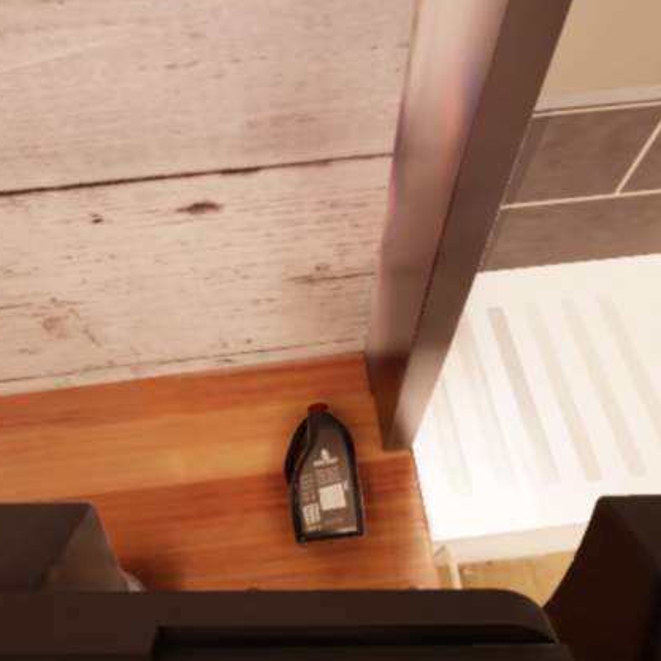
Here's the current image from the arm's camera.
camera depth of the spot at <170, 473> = 221 mm.
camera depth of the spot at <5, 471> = 220 mm.
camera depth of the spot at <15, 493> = 215 mm.
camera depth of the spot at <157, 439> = 227 mm.
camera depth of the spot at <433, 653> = 39 mm.
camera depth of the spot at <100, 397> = 236 mm.
